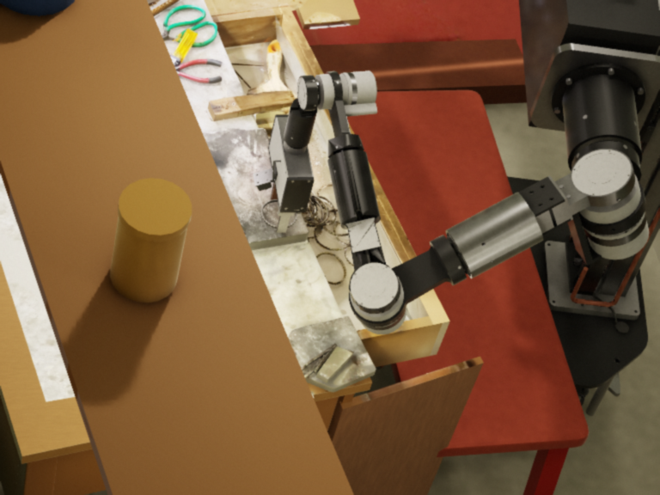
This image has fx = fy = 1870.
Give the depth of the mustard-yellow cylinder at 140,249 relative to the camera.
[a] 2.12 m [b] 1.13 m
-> a
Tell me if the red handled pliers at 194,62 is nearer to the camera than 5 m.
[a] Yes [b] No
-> a
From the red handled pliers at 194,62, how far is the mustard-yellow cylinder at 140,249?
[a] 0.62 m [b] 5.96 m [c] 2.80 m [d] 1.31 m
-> d
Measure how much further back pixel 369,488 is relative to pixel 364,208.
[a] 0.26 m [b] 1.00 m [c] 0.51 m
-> c
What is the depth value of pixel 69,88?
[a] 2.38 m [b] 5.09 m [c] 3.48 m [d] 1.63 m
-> a
